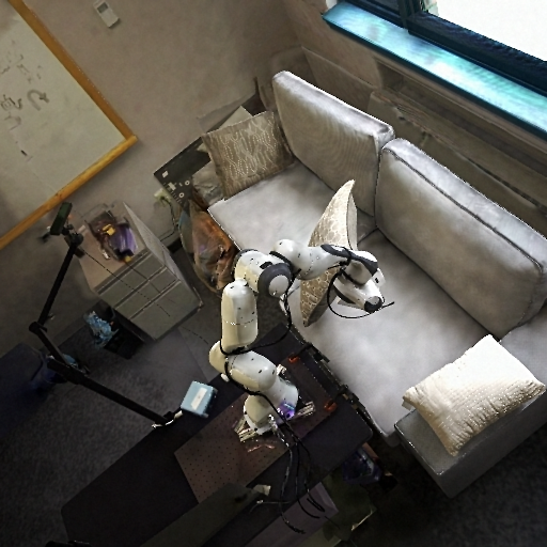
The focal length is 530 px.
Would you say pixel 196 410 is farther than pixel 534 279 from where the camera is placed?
Yes

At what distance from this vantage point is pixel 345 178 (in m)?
2.723

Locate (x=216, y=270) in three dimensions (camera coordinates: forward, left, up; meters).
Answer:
(3.145, 0.338, 0.016)

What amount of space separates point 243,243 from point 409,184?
1.053m

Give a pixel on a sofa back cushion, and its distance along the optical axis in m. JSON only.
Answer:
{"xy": [484, 255], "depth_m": 2.045}

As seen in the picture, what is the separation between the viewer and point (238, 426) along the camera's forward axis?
2.022 m

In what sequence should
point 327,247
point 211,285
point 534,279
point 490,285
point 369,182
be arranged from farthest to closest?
1. point 211,285
2. point 369,182
3. point 490,285
4. point 534,279
5. point 327,247

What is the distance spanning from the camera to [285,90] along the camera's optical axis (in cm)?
288.7

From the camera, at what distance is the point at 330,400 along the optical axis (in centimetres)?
194.0

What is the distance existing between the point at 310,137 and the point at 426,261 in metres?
0.946

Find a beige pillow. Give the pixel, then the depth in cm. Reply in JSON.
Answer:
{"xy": [235, 161], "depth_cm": 305.6}

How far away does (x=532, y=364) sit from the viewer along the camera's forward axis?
1.977m

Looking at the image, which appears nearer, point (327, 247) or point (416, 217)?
point (327, 247)

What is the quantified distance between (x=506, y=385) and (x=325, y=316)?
0.904m

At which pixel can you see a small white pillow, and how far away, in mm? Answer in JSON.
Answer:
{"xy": [454, 403], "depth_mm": 1888}

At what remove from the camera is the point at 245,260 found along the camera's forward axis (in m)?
1.623

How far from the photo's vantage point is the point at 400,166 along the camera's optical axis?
232.7cm

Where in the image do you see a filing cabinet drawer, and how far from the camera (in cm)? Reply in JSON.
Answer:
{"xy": [156, 323], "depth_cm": 331.0}

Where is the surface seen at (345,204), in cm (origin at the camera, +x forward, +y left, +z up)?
(234.1, -31.7, 30.3)

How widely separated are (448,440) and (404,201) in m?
1.021

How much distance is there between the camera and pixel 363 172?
258.3cm
